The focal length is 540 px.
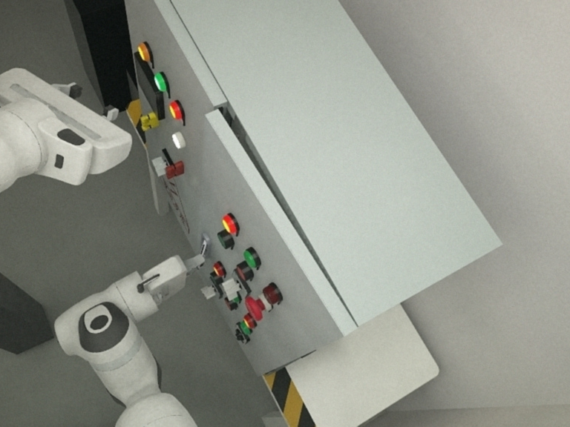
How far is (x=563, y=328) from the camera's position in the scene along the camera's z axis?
1.010 metres

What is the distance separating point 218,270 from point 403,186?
1.603ft

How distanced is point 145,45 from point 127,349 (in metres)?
0.511

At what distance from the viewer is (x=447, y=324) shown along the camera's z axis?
1387mm

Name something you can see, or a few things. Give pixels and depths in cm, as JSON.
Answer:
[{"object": "cabinet door", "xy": [273, 288], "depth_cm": 78.9}]

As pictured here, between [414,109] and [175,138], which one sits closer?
[175,138]

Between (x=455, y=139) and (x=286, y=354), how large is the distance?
522 mm

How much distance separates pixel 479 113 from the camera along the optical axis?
96.8cm

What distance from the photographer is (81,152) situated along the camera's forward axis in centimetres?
67.6

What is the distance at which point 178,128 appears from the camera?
970mm

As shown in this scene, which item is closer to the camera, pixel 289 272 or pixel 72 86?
pixel 289 272

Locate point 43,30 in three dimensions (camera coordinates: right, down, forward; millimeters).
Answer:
(-1129, -854, 2512)

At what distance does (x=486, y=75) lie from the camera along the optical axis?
917 millimetres

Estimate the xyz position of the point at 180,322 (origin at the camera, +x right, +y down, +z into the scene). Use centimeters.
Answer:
(-41.5, 43.5, 214.7)

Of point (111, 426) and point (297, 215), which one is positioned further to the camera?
point (111, 426)

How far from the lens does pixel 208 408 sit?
6.730 ft

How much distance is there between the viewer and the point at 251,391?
6.888 feet

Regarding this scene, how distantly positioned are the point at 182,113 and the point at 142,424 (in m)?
0.470
